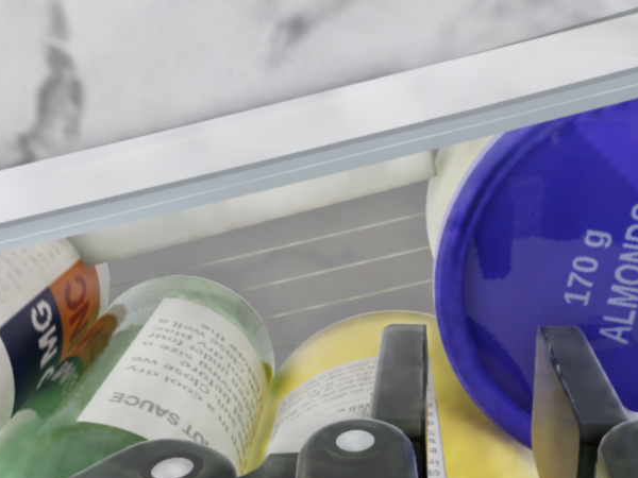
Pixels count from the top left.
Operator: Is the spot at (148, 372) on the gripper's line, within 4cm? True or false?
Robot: False.
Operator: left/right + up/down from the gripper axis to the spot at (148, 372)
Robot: Move the gripper 6.5cm left and 1.6cm down.
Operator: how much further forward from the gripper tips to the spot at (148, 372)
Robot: About 3.9cm.
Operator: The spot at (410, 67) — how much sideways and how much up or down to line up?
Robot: I'd say 1.0cm left and 4.1cm up.
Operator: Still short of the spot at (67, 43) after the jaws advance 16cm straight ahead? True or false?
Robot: False.
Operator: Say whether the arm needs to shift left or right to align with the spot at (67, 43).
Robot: My answer: left.
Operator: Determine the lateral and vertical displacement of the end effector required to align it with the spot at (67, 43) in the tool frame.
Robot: Move 10.0cm left and 4.7cm up.
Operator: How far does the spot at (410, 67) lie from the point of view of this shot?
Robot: Close to 22.8cm.
